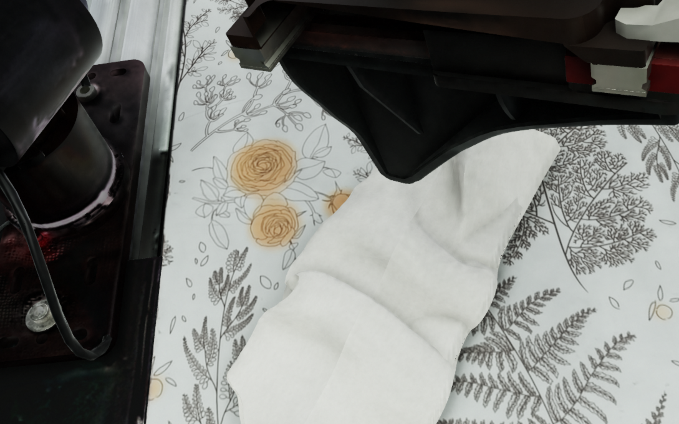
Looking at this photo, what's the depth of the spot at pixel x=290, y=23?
16 centimeters
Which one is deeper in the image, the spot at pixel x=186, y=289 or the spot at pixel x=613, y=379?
The spot at pixel x=186, y=289
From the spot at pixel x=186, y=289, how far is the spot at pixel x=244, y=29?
22 centimeters
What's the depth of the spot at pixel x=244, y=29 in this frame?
15 centimeters
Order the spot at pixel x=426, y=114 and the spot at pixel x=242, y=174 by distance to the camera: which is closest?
The spot at pixel x=426, y=114
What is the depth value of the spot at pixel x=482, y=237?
32 centimeters
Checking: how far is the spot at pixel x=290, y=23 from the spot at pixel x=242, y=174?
23 centimeters
